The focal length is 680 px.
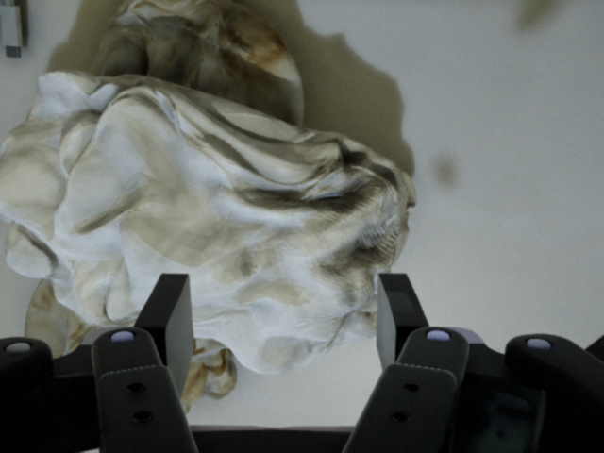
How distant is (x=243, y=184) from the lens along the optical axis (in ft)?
0.881

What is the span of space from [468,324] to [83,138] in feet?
0.757

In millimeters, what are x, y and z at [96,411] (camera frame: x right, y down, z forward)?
(-40, 36, 131)

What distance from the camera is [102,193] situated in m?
0.281

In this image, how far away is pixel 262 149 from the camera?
0.272 m

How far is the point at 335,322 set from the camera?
29.8 cm

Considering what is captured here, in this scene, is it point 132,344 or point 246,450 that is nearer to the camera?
point 246,450

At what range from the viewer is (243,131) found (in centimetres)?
27.6

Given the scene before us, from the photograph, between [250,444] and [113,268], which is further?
[113,268]

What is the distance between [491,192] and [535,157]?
2.9cm

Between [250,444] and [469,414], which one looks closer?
[250,444]

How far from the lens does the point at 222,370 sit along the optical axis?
365 millimetres

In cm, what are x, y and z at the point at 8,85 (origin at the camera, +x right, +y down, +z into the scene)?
(-16.2, -7.8, 37.3)

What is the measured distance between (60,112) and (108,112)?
0.039 m

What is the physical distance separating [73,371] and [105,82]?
0.587 ft

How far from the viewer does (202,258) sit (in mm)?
268

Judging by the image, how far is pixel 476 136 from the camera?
35.6cm

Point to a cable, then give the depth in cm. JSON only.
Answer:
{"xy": [7, 10], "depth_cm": 34.8}
